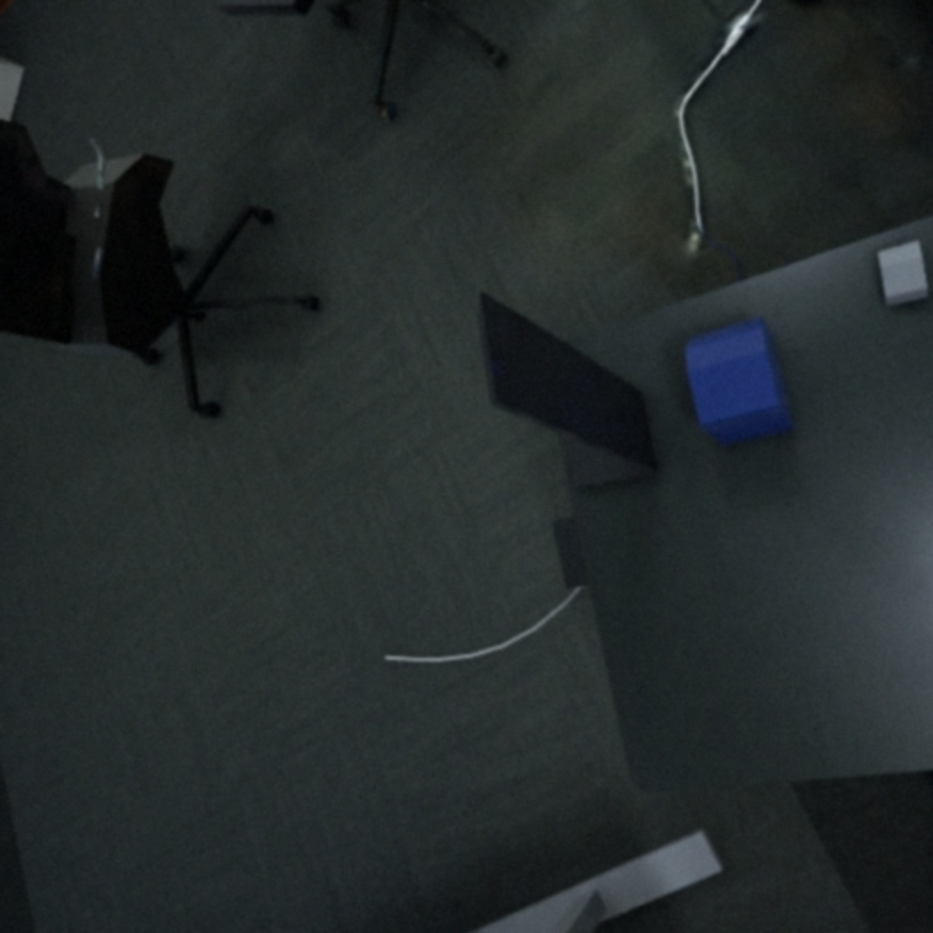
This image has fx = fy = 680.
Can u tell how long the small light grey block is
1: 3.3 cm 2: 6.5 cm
2
